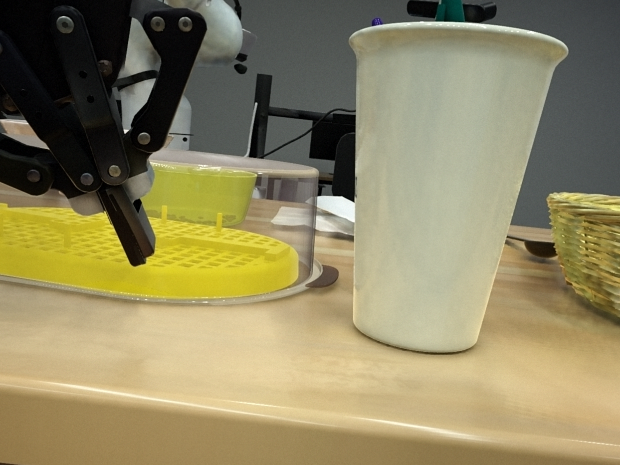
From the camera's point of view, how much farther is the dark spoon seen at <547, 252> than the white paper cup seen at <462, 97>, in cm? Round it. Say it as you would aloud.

twenty-seven centimetres

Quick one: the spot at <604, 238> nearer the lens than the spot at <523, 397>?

no

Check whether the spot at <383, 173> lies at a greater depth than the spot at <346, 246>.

no

